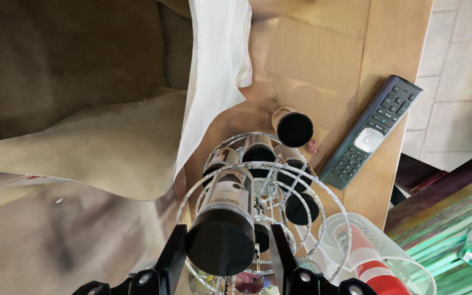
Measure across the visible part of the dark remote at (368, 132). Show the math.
Physical span ≈ 4.7 cm
Endpoints: (356, 123), (381, 142)
Span in pixels = √((381 - 356)² + (142 - 123)²) = 31 px
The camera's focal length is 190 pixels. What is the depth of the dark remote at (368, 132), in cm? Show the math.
Distance = focal length × physical span / span in pixels = 190 × 4.7 / 31 = 28.8 cm
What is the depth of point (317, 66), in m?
0.288
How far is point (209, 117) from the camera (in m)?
0.100
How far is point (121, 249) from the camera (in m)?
0.209
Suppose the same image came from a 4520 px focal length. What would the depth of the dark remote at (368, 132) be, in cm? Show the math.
Distance = focal length × physical span / span in pixels = 4520 × 4.7 / 31 = 685.3 cm
